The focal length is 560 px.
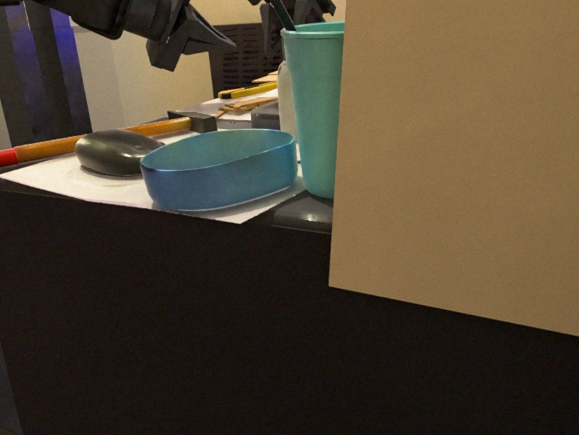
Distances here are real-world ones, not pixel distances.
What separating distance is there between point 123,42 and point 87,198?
86.20 inches

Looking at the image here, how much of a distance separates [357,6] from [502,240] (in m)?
0.133

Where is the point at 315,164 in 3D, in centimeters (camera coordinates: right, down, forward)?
(1.6, -3.4, 35.1)

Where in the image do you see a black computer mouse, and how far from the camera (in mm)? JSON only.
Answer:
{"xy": [107, 159], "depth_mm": 432}

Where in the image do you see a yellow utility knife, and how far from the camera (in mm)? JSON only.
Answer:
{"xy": [234, 92], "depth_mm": 769}

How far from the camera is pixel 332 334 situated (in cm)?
35.2

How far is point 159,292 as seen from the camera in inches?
16.52

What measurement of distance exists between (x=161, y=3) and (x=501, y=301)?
531 millimetres

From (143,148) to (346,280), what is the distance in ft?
0.683

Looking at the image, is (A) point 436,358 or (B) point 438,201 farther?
(A) point 436,358

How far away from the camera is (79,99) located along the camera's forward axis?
3.625 ft

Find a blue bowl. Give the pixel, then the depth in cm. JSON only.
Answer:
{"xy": [188, 186], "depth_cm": 33.9}

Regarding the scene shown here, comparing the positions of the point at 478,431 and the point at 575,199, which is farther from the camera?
the point at 478,431

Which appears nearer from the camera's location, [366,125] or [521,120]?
[521,120]

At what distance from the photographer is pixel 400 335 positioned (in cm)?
32.7

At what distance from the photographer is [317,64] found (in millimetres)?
315

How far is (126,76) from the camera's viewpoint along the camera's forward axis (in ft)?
7.982

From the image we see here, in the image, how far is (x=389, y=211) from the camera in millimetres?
299

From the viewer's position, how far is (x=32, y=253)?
484 millimetres

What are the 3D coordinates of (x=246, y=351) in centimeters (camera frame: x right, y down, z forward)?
(-3.0, 9.5, 39.6)
